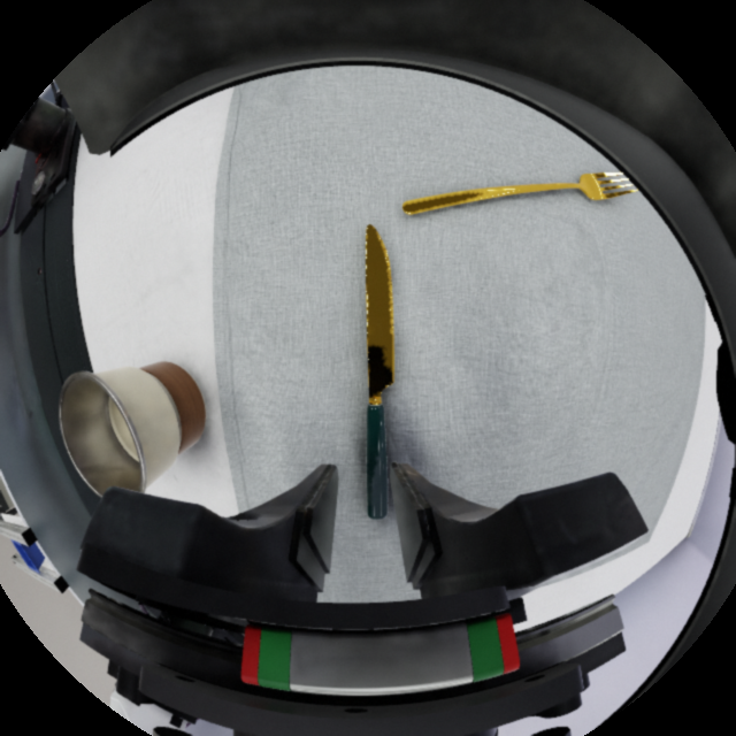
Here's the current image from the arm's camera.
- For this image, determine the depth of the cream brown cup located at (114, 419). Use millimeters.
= 149
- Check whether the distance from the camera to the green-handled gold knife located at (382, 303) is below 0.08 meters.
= No
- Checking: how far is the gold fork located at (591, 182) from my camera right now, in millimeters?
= 153
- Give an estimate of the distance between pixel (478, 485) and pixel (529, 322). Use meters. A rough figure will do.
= 0.12
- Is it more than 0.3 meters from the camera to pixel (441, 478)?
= No
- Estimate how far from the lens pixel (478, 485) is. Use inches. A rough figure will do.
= 8
